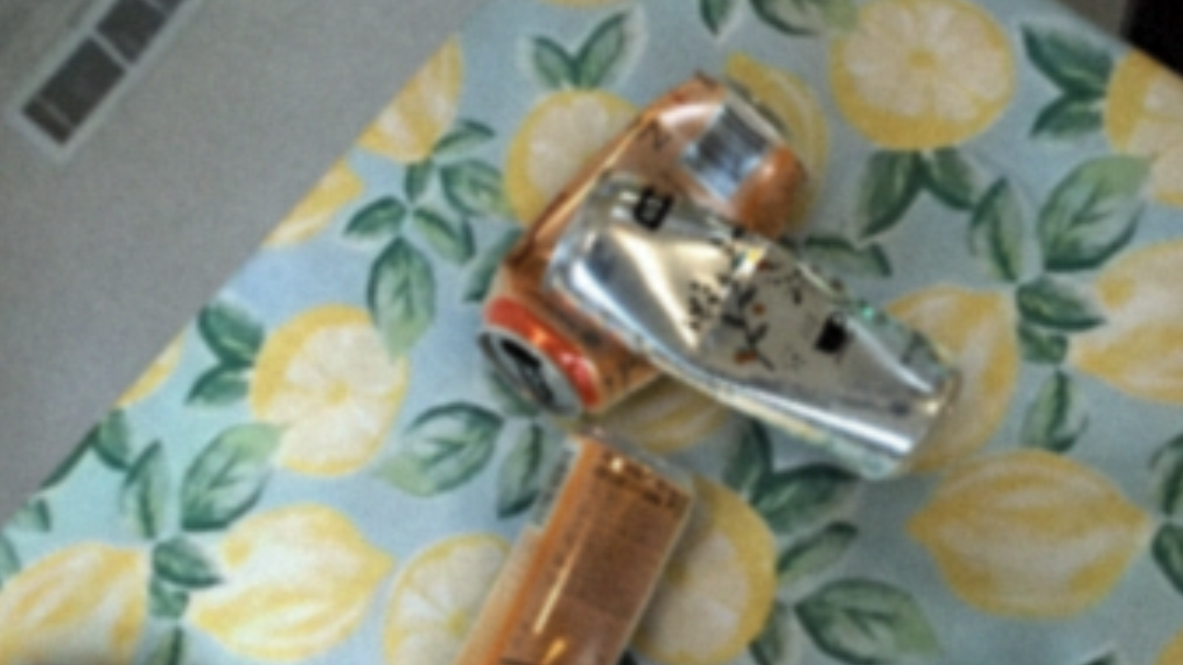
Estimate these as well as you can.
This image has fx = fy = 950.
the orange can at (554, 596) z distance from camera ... 34.4 cm.
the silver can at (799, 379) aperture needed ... 5.9 cm.
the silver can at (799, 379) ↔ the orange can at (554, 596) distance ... 11.8 cm.
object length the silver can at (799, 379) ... 15.1 cm.
